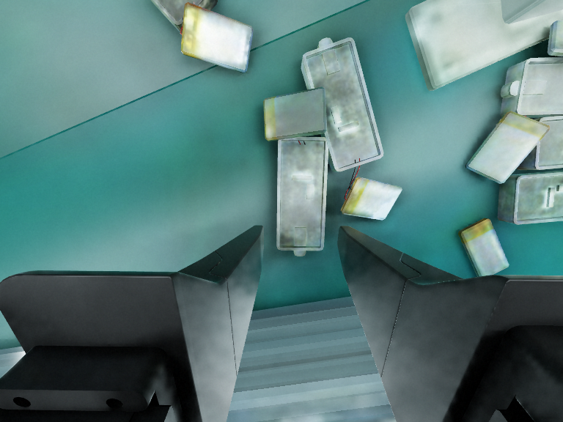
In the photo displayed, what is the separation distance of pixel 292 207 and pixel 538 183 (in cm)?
13.0

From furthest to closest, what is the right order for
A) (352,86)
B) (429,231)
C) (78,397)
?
(429,231) → (352,86) → (78,397)

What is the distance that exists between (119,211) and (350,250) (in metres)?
0.126

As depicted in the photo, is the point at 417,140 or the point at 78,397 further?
the point at 417,140

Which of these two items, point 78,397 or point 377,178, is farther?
point 377,178

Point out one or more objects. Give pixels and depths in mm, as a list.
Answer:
- loose white battery [472, 238]: 133 mm
- translucent case [299, 156]: 121 mm

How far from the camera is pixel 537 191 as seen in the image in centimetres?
12.5

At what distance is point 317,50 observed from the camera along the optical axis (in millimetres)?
111

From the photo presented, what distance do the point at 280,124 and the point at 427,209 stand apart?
0.313 ft

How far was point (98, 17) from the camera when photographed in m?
0.121

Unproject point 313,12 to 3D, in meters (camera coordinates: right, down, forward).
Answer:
(0.016, -0.102, 0.121)

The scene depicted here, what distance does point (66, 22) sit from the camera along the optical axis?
0.121 m

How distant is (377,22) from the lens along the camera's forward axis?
0.119 metres

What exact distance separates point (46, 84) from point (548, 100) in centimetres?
25.9

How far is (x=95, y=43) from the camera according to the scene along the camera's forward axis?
0.402 ft

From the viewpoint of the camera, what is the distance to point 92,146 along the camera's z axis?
5.00 inches

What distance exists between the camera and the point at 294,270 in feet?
0.457

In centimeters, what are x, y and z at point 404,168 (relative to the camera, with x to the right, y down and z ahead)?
(6.8, -2.3, 13.0)
